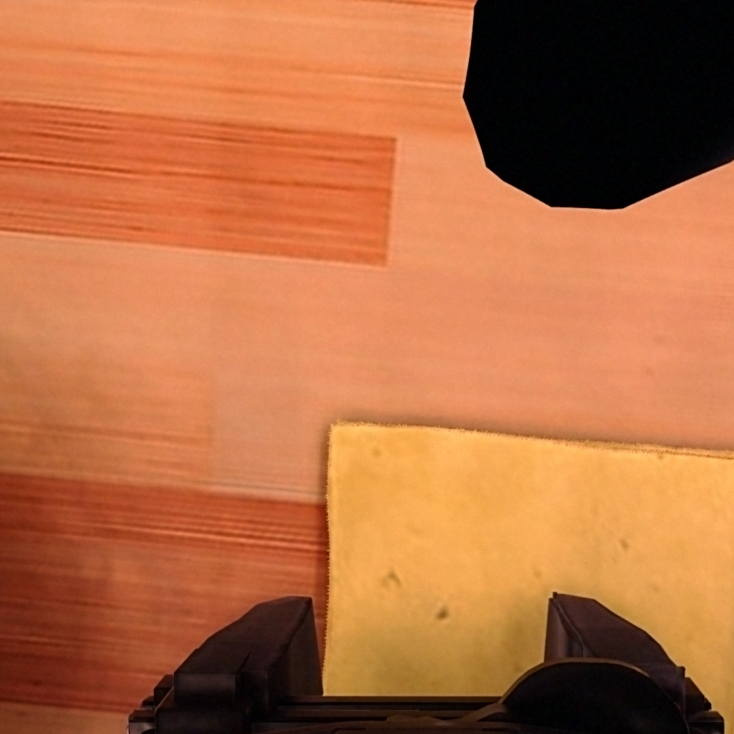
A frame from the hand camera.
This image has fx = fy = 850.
In the wrist view, how should the gripper be shifted to sit in line with the spot at pixel [448, 99]?
0.4 centimetres to the right, 12.6 centimetres up
How far do I need to slide sideways to line up with the spot at pixel [451, 507]?
0.4 centimetres to the right
pointing at the spot at pixel [464, 36]: required horizontal and vertical move
0.8 centimetres to the right, 14.1 centimetres up
Tell me whether the jaws would still fall short of the spot at pixel [451, 507] once pushed 2.7 centimetres along their axis.
no
